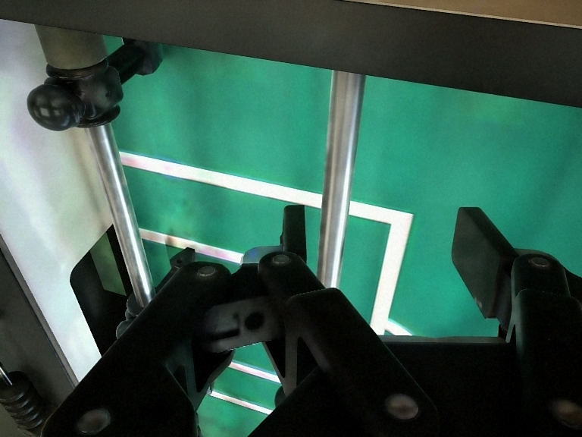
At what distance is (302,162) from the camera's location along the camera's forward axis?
0.350 m

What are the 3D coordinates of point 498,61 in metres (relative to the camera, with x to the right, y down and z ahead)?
(0.069, -0.053, 0.160)

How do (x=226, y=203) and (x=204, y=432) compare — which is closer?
(x=226, y=203)

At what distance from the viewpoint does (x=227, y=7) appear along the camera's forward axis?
6.99 inches

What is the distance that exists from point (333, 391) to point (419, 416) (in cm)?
1.8

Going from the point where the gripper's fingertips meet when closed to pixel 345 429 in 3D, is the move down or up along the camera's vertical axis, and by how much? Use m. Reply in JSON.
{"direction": "down", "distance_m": 0.032}

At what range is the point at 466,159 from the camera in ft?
1.008

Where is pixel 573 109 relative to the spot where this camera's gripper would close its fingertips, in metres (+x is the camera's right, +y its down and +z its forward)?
(0.127, -0.064, 0.095)

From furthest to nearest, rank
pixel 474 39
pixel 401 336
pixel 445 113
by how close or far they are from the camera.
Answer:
pixel 445 113, pixel 474 39, pixel 401 336

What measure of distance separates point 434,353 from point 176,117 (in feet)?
1.004

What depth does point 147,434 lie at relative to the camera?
7.5 centimetres

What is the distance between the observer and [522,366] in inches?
3.34

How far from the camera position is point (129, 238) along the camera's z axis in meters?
0.337

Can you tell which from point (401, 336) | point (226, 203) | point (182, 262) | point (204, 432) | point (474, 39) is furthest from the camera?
point (204, 432)

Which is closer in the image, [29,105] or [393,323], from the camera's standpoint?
[29,105]

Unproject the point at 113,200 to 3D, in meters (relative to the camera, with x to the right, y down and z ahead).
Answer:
(-0.116, -0.012, 0.313)

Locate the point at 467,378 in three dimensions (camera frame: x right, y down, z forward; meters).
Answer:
(0.033, 0.030, 0.089)

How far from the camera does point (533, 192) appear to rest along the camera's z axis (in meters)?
0.307

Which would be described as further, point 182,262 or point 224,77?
point 182,262

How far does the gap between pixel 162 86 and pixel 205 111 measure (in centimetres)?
3.6

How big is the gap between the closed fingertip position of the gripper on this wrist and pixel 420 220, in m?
0.187

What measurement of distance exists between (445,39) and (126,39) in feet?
0.683

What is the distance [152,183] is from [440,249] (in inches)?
9.63

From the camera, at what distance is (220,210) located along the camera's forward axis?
409 mm

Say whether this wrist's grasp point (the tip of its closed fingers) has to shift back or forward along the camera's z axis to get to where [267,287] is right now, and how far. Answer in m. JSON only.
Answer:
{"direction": "back", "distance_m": 0.056}

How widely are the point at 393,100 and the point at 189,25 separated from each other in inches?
5.96

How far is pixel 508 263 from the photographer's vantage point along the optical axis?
132 millimetres
